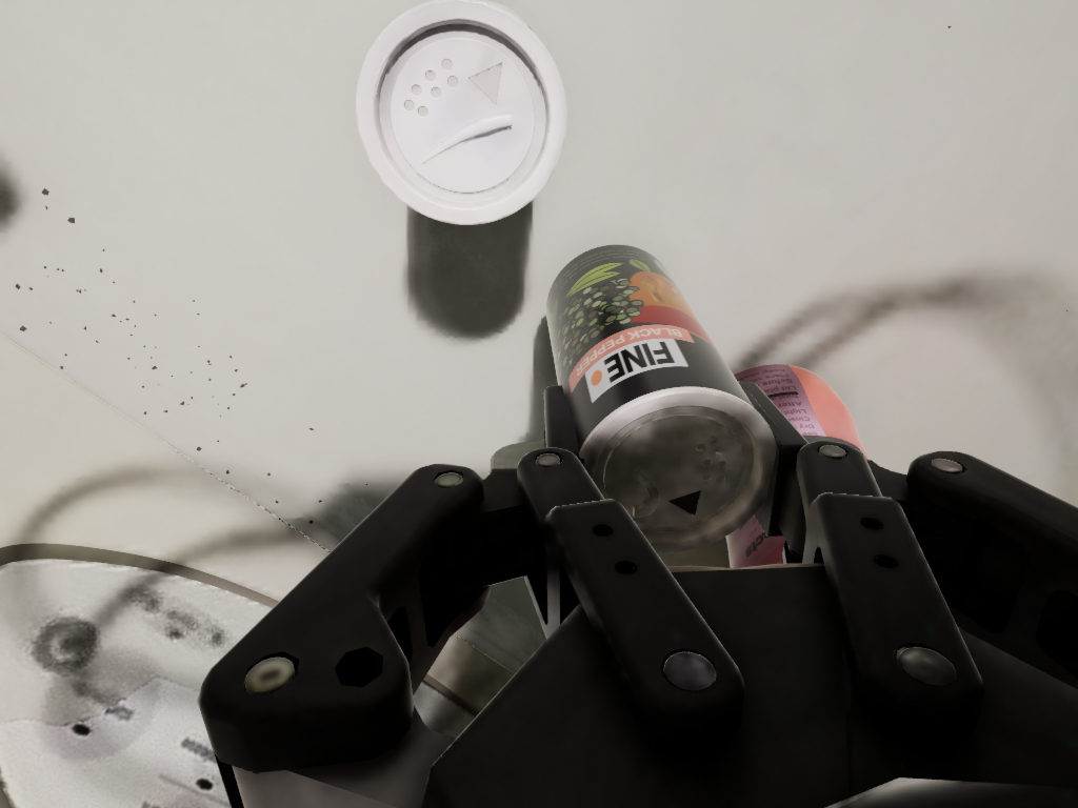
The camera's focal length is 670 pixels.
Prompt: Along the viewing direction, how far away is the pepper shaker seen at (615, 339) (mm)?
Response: 150 millimetres

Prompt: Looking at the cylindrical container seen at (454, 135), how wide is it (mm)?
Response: 29 millimetres

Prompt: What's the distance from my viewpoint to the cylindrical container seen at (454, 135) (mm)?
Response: 135 millimetres

